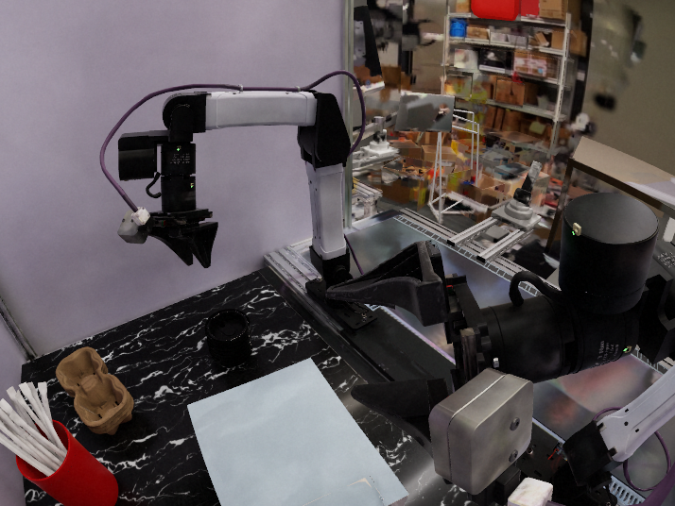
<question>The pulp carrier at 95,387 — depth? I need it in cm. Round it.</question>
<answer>53 cm.</answer>
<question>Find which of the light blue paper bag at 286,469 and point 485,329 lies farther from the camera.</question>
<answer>The light blue paper bag at 286,469.</answer>
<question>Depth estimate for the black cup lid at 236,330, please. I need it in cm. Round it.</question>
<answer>68 cm.</answer>
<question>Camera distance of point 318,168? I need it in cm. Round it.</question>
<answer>60 cm.</answer>
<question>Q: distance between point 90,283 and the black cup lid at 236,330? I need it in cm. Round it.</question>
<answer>42 cm.</answer>
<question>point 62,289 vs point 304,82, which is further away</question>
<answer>Point 304,82.</answer>
